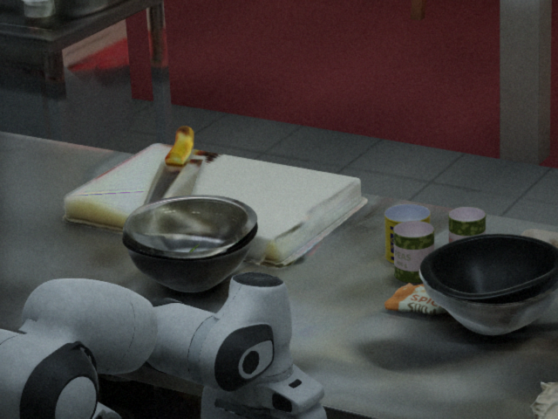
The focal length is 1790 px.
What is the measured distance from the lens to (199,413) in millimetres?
3297

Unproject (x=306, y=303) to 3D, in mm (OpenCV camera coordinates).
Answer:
(45, 153, 2936)

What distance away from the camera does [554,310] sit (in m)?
2.87

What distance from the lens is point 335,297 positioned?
2.95m

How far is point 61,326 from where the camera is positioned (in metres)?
2.07

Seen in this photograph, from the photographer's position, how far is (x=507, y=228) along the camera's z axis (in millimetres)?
3179

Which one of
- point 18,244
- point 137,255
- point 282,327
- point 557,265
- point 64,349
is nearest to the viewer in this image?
point 64,349

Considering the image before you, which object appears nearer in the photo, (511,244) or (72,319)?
(72,319)

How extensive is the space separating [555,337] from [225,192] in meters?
0.74

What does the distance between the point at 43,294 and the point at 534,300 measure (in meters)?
0.91

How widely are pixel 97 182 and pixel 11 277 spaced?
318 millimetres

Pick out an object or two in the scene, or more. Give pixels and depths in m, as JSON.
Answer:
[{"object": "cleaver", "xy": [168, 177], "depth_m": 3.318}, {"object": "steel bowl", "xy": [193, 223], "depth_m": 3.064}]

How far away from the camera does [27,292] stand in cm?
302.1

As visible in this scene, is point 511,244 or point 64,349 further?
point 511,244

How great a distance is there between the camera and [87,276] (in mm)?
3072

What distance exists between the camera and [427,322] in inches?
112.31

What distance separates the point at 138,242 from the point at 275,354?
576 millimetres

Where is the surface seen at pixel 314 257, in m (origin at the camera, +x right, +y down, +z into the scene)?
(0.061, 0.082, 3.103)
